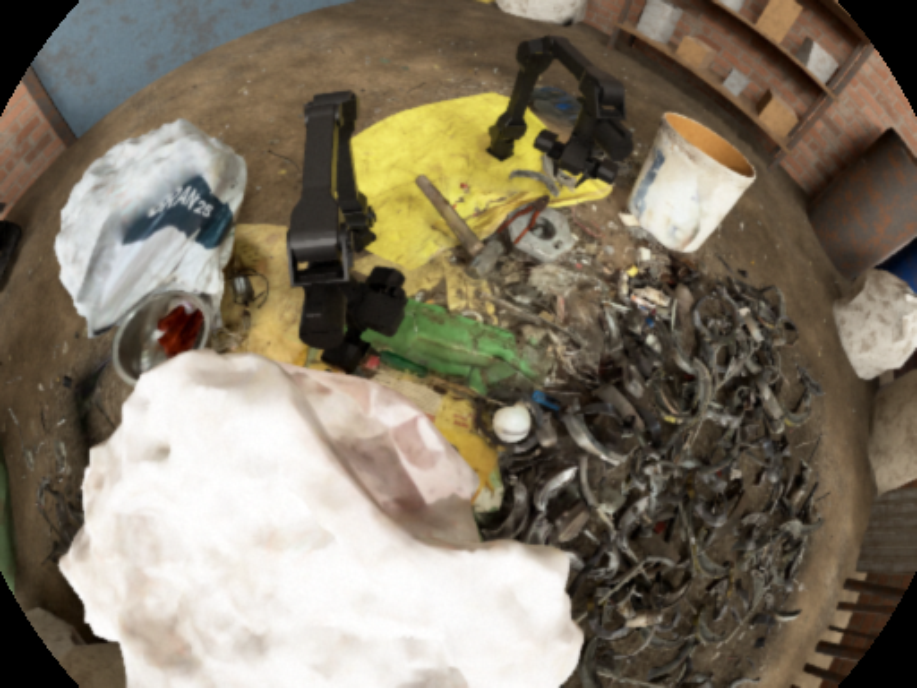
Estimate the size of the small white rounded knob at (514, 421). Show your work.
Actual span ≈ 7.2 cm
Endpoints: (494, 430), (529, 416)
Span in the image = sqrt((529 - 494)^2 + (430 - 416)^2) = 38 px
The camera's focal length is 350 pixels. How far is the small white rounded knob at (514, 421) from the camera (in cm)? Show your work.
Distance from the camera = focal length * actual span / span in the image = 350 * 7.2 / 38 = 66.3 cm
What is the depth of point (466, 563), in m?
0.22
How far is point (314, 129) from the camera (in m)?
0.38
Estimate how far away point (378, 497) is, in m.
0.26
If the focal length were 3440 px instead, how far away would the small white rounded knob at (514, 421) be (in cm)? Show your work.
Distance from the camera = focal length * actual span / span in the image = 3440 * 7.2 / 38 = 651.8 cm
